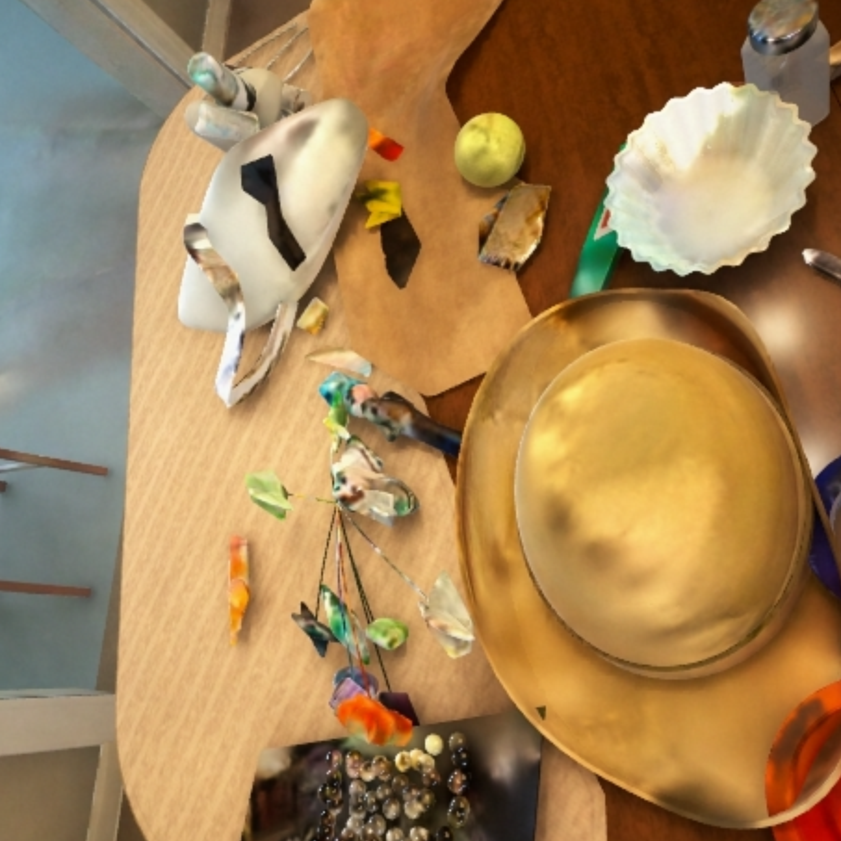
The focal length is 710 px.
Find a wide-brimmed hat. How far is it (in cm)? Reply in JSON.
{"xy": [682, 543], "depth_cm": 39.7}
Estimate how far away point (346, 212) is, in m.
0.750
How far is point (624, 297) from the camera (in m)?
0.572
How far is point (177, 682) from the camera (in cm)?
70.6
